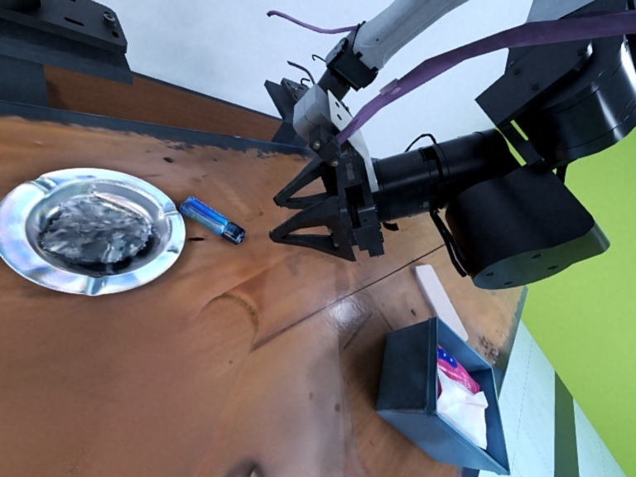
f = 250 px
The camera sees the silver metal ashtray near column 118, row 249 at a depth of 8.5 inches.
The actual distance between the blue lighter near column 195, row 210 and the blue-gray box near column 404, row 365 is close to 12.0 inches.
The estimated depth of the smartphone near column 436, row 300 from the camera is 19.3 inches.
